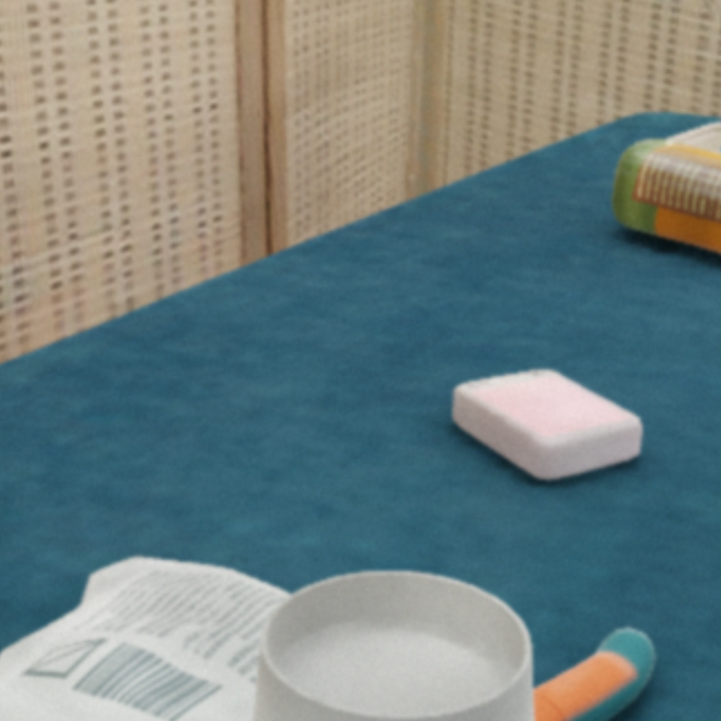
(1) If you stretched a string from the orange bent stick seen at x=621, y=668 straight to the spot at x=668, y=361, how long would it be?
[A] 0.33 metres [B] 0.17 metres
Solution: [A]
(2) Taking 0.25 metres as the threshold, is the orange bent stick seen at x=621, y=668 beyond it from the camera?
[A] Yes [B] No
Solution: [A]
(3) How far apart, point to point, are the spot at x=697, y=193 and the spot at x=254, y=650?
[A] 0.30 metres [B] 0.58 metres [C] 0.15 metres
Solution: [B]
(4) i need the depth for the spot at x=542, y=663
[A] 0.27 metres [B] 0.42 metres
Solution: [B]
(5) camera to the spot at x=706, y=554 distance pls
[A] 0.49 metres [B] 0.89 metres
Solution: [A]
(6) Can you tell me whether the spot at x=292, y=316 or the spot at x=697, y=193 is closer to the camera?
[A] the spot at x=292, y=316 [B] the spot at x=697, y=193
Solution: [A]
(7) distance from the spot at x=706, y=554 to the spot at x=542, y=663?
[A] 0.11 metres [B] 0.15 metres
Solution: [A]
